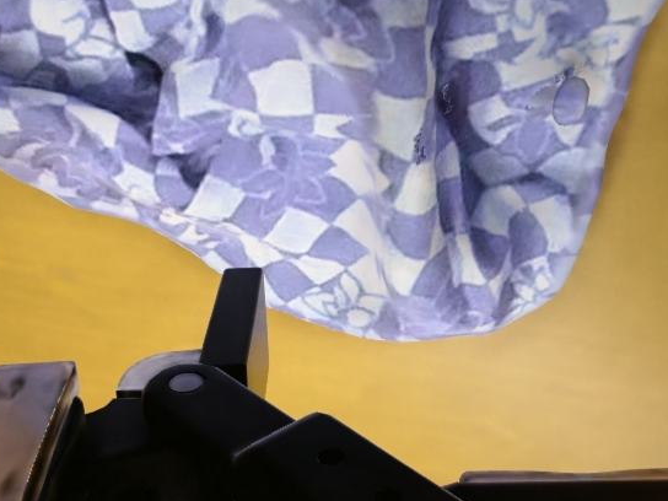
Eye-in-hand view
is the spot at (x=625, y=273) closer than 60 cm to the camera yes
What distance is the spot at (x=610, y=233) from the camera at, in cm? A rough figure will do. 26 cm
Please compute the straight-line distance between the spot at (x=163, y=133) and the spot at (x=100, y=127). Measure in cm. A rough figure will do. 2 cm
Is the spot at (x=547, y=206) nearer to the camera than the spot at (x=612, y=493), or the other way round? the spot at (x=612, y=493)
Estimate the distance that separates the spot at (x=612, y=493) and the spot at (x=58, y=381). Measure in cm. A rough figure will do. 7 cm
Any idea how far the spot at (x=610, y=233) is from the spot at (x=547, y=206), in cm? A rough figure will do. 4 cm
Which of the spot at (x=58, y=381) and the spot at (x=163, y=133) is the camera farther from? the spot at (x=163, y=133)
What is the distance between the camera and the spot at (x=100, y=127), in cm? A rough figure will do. 25 cm
